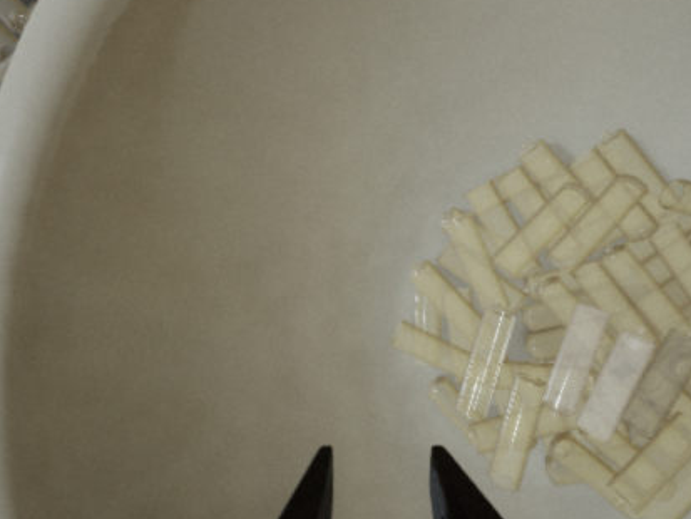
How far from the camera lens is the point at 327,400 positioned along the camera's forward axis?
175 mm

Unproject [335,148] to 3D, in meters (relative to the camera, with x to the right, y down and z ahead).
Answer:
(-0.004, -0.046, 0.152)

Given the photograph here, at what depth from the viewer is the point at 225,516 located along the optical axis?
141 millimetres

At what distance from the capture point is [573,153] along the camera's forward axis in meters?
0.194

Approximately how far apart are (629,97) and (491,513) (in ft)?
0.655

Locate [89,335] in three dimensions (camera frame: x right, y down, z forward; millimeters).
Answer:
(-75, 22, 116)

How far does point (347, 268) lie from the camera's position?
0.179 meters

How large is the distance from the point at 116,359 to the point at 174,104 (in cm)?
8.0

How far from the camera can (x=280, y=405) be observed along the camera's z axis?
6.29 inches

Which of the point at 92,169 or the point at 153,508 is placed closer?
the point at 92,169

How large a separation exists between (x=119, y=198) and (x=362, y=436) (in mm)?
145

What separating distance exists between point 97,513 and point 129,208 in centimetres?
9.1

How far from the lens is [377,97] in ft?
0.495

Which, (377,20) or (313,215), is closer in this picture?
(377,20)

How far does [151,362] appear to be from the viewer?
0.420ft

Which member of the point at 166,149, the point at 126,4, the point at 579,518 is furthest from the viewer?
the point at 579,518

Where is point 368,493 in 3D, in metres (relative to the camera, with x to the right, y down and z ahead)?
(0.011, 0.106, 0.178)

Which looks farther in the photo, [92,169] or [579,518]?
[579,518]

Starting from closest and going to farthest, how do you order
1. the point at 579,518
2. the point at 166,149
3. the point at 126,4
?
the point at 126,4 < the point at 166,149 < the point at 579,518

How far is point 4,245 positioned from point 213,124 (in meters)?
0.063

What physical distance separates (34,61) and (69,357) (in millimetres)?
79

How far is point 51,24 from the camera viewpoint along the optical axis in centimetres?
9.2

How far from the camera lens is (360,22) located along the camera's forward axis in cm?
13.1
